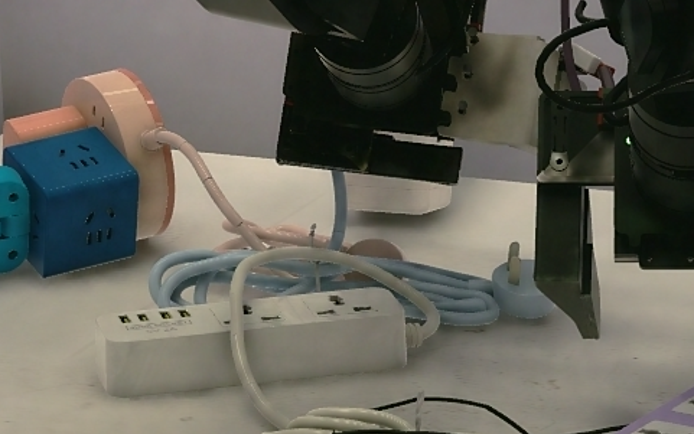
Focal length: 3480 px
The white power strip at (x=316, y=333) nearer to the lens than the spot at (x=5, y=49)? Write 1 for yes and 0 for no. Answer: 1
how far away is the dark blue plug adapter at (x=93, y=218) from the spot at (x=505, y=205)
[cm] Roughly is fine. Leave out the unit. Answer: 27
How much depth separates the spot at (x=94, y=403) from the spot at (x=357, y=201), in cm? Roughly is fine. Leave out the unit. Answer: 29
How far would I have to move to get from the spot at (x=94, y=403) to the peach round power strip at (x=111, y=101) in a straight line, in cm? Roughly is fine. Leave out the unit. Answer: 28
Give me the range from the camera to the peach round power strip at (x=111, y=101). [cm] Roughly is fine. Leave out the unit. Answer: 202
Camera-to-dark blue plug adapter at (x=93, y=218) range, in cm? Roughly is fine. Leave out the unit. Answer: 199
Say how far the spot at (x=466, y=159) is from the white power strip at (x=316, y=333). [cm] Roughly is fine. Leave out the unit. Answer: 43
